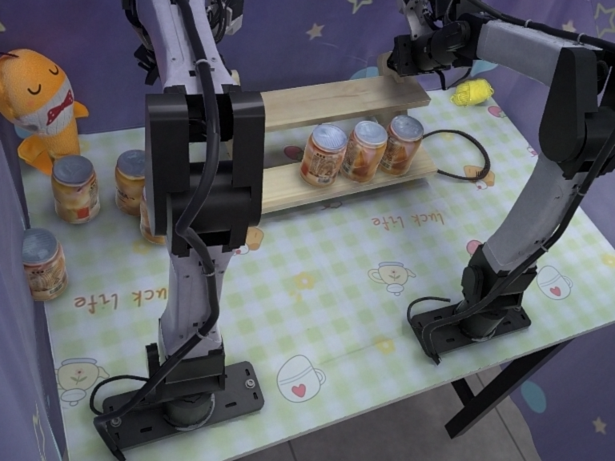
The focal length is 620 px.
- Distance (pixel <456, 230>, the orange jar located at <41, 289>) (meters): 0.7
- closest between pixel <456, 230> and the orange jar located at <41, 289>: orange jar located at <41, 289>
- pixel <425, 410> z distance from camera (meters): 1.7
